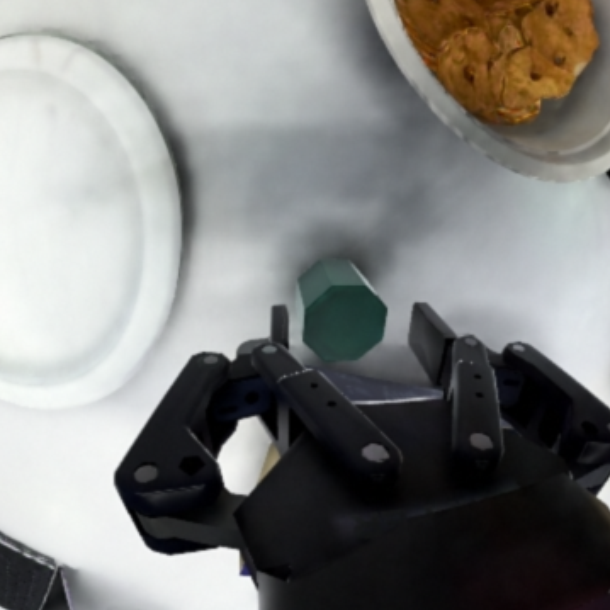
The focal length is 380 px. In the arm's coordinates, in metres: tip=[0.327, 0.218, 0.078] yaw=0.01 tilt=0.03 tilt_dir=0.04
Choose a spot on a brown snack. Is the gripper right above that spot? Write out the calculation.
Brown snack: at (427, 12)
Going straight down, the gripper lands at: (335, 291)
Offset right in the image ≈ 0.035 m
Offset up in the image ≈ 0.144 m
Image right, in the arm's axes = (cos(yaw), sin(yaw)) = (cos(0.01), sin(0.01)) = (1.000, 0.010)
Image up, in the arm's axes = (-sin(yaw), cos(yaw)) = (-0.010, 1.000)
Move = offset right × image right + offset up × image up = 0.035 × (1.000, 0.010) + 0.144 × (-0.010, 1.000) = (0.034, 0.144) m
Goal = tip + move = (0.327, 0.218) + (0.034, 0.144) = (0.361, 0.362) m
Distance to move = √(0.034² + 0.144²) = 0.148 m
Lined up (within 0.02 m)? 0.148 ≥ 0.02, so no
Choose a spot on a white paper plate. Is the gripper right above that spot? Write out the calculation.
White paper plate: at (58, 310)
Going straight down, the gripper lands at: (335, 291)
Offset right in the image ≈ -0.161 m
Offset up in the image ≈ -0.003 m
Image right, in the arm's axes = (cos(yaw), sin(yaw)) = (cos(0.01), sin(0.01)) = (1.000, 0.010)
Image up, in the arm's axes = (-sin(yaw), cos(yaw)) = (-0.010, 1.000)
Move = offset right × image right + offset up × image up = -0.161 × (1.000, 0.010) + (-0.003) × (-0.010, 1.000) = (-0.161, -0.005) m
Goal = tip + move = (0.327, 0.218) + (-0.161, -0.005) = (0.166, 0.213) m
Distance to move = √((-0.161)² + (-0.005)²) = 0.161 m
Lined up (within 0.02 m)? 0.161 ≥ 0.02, so no
